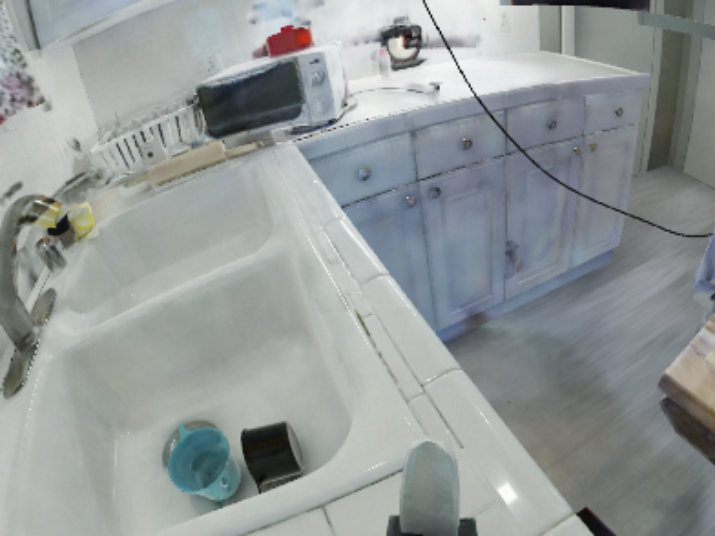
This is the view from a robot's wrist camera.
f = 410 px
Camera-to-spot at (383,203) range? Answer in a sentence. The spot at (383,203) sits about 1.101 metres away.
Does the red cylinder at pixel (298,42) fall at a range of less than 0.37 metres from the camera? True or false? False
The drawer at pixel (378,157) — depth? Answer in a sentence. The camera is 1.024 metres from the drawer at pixel (378,157).
How long would a straight line from the red cylinder at pixel (298,42) to the spot at (500,319) be? Tell me briefly. ~1.252 metres
